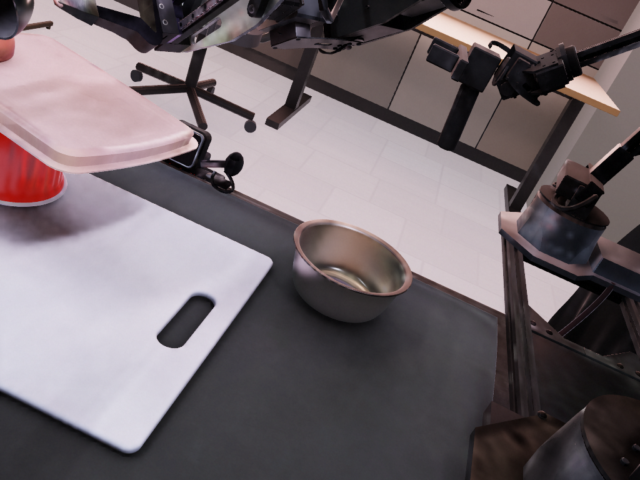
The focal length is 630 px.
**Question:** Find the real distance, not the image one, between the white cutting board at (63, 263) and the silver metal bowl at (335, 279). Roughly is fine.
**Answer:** 0.26 metres

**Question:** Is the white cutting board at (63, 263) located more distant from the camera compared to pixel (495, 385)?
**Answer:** No

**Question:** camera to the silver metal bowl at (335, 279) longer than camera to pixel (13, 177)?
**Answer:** Yes

